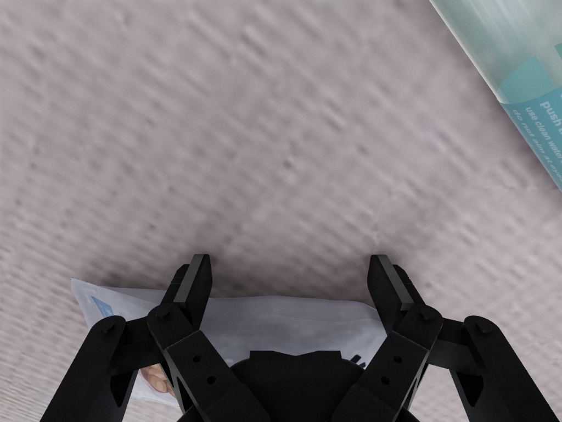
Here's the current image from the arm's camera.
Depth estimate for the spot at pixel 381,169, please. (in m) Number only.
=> 0.135
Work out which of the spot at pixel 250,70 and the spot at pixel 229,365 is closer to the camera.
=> spot at pixel 250,70
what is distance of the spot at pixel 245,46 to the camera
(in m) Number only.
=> 0.114
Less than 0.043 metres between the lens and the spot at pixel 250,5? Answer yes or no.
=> No.
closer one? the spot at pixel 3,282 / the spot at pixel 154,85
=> spot at pixel 154,85
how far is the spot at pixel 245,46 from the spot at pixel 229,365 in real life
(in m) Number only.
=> 0.141
